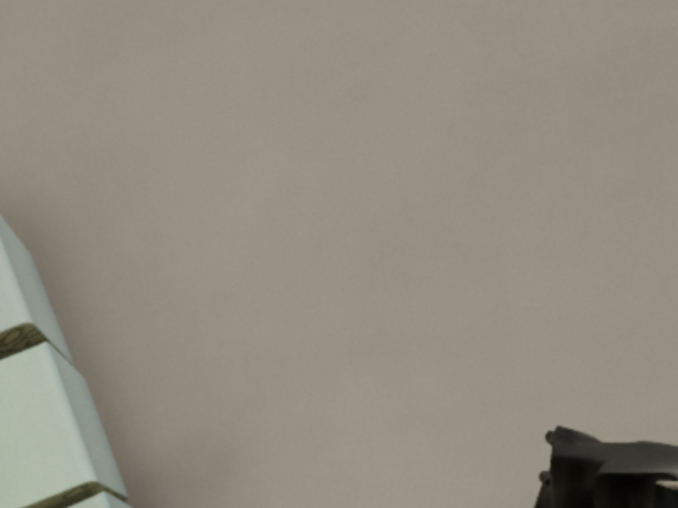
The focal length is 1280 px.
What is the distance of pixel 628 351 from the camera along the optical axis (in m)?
0.213

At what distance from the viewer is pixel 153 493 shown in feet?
0.671

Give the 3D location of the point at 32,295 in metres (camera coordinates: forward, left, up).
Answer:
(0.188, 0.046, -0.006)

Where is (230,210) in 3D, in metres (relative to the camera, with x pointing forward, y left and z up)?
(0.217, 0.018, 0.007)

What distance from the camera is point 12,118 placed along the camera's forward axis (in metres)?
0.220

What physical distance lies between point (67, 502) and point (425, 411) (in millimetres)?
62

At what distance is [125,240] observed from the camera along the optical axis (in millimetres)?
215

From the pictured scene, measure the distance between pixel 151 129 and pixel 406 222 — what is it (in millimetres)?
47

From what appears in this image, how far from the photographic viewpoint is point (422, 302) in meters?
0.214

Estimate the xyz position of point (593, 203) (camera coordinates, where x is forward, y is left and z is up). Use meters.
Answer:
(0.220, -0.043, 0.009)

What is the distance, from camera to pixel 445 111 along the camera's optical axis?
223mm

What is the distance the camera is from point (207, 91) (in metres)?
0.223

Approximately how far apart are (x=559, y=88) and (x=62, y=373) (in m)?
0.101

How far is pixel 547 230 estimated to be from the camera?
0.218 metres

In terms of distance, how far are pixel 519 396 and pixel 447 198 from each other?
0.117ft

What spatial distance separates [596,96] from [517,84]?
1.4cm

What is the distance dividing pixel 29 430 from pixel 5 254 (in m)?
0.025

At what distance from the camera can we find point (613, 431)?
21.0 centimetres
